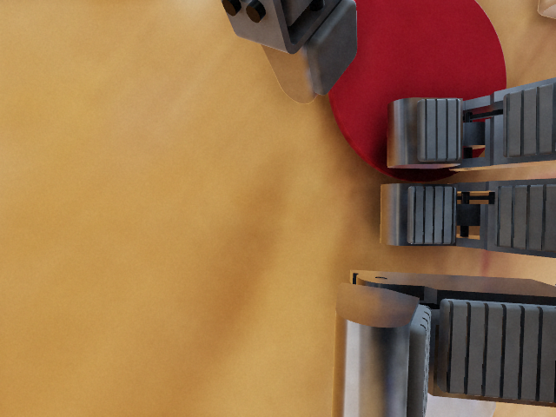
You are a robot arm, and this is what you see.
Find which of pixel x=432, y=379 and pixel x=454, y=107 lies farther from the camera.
That would be pixel x=454, y=107.
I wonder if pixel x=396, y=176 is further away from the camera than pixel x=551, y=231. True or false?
true
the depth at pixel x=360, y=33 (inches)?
Roughly 4.4 in.
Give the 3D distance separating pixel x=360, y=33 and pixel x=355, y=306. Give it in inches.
Somewhere around 4.0 in.
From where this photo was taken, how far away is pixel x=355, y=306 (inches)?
The depth is 2.2 in.
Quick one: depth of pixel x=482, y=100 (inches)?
About 4.1 in.
